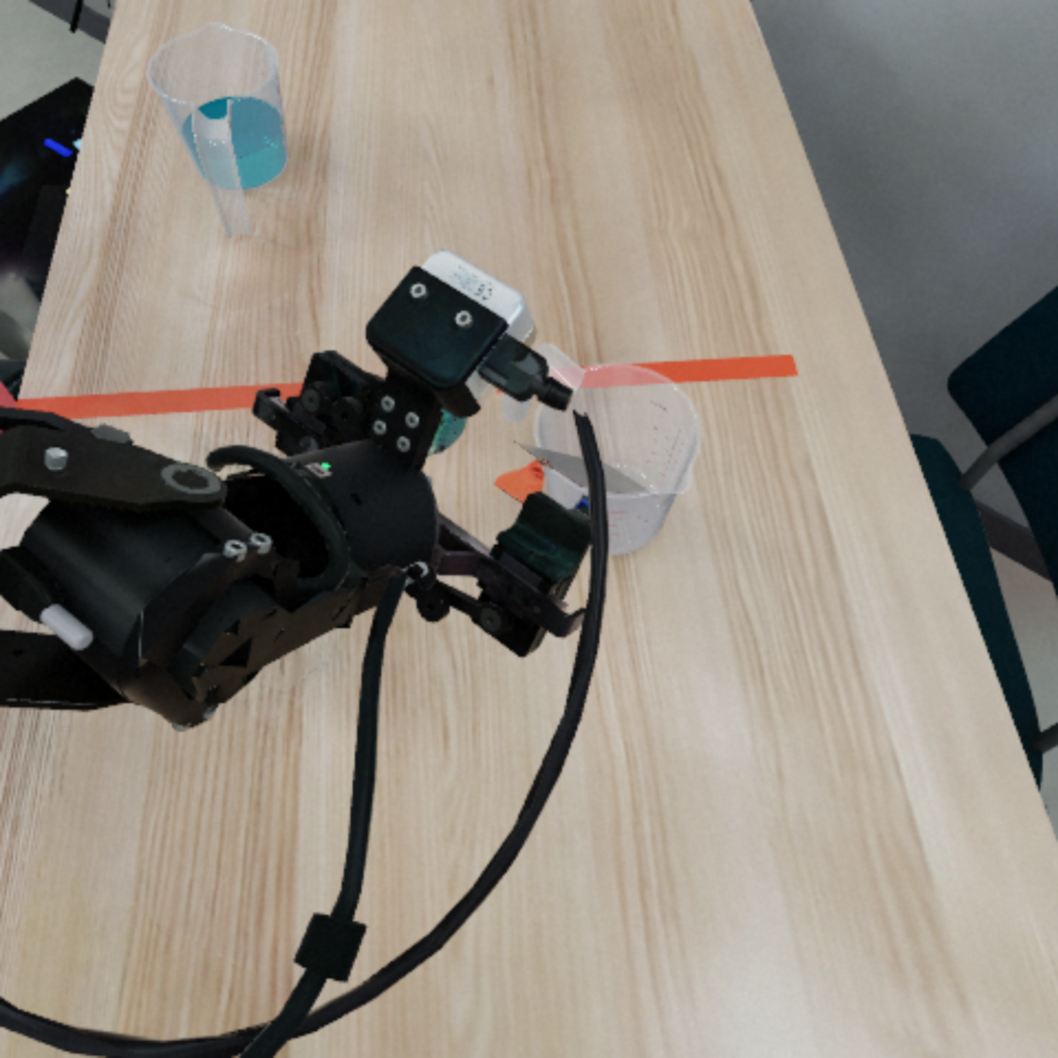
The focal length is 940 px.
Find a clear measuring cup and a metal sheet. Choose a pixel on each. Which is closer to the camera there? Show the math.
Clear measuring cup: at (214, 78), depth ≈ 73.6 cm
Metal sheet: at (512, 483), depth ≈ 42.1 cm
Compare the depths: 42.1 < 73.6
Answer: metal sheet
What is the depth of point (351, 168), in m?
0.764
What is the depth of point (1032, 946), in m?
0.473
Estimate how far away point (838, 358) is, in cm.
67.3
